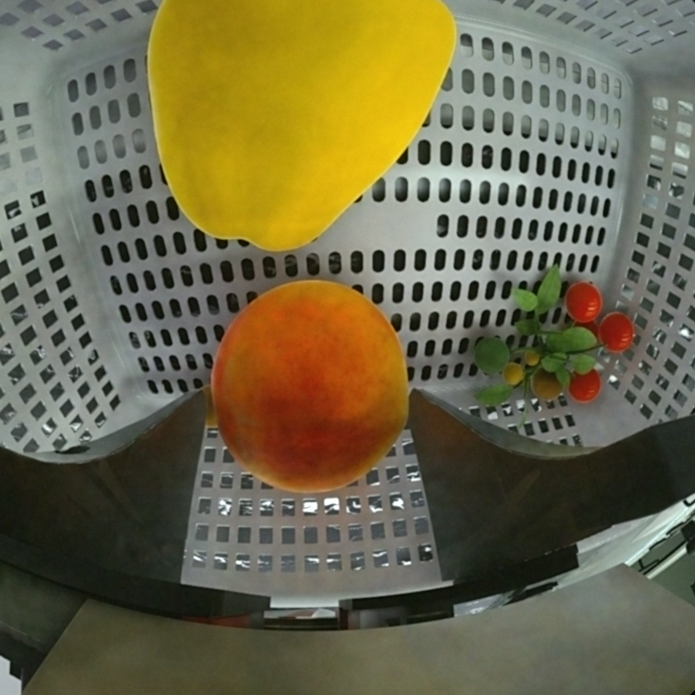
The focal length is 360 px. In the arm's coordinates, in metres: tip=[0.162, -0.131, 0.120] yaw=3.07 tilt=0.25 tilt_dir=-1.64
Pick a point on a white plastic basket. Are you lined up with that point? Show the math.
White plastic basket: pixel (40, 75)
Where the gripper would land: (307, 343)
Gap right in the picture: about -0.110 m
Gap up in the picture: about 0.137 m
Picture right, in the arm's axes = (cos(yaw), sin(yaw)) = (cos(3.07), sin(3.07)) = (-0.997, 0.072)
Picture up, in the arm's axes = (-sin(yaw), cos(yaw)) = (-0.072, -0.997)
Move = gap right * picture right + gap up * picture up = -0.110 * (-0.997, 0.072) + 0.137 * (-0.072, -0.997) = (0.100, -0.145) m
Goal = tip + move = (0.162, -0.131) + (0.100, -0.145) = (0.262, -0.276) m
Distance to move = sqrt(0.100^2 + (-0.145)^2) = 0.176 m
Lined up (within 0.02 m)? 0.176 >= 0.02, so no
